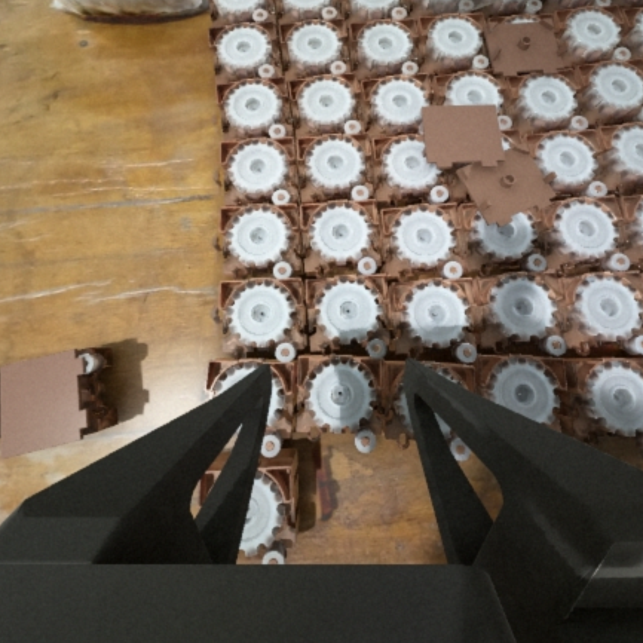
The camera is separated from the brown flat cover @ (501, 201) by 6.8 inches.
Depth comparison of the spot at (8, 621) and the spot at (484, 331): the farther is the spot at (484, 331).
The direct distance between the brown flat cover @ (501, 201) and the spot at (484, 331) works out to 3.8 inches.
